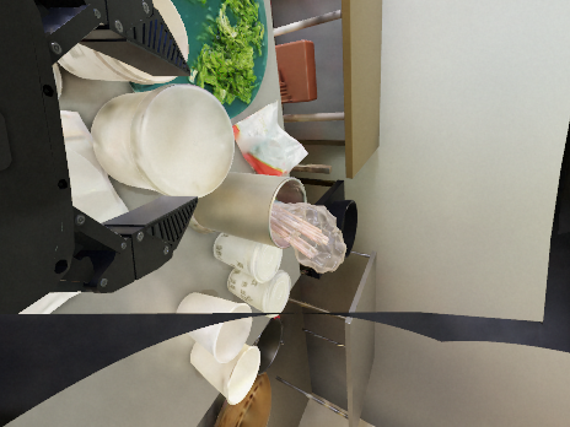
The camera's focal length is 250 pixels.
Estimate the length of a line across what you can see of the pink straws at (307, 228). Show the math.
True size ≈ 11.7 cm
Opposite edges: (284, 203), (340, 264)
Apparent size = √((340 - 284)² + (264 - 203)²) = 83 px
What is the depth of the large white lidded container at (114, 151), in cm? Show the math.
True size ≈ 9.3 cm
Opposite edges: (120, 95), (123, 182)
Apparent size = √((123 - 120)² + (182 - 95)²) = 87 px
Depth = focal length × true size / apparent size = 250 × 9.3 / 87 = 26.7 cm
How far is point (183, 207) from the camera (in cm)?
17.0
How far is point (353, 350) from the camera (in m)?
1.586
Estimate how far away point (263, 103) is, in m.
0.538
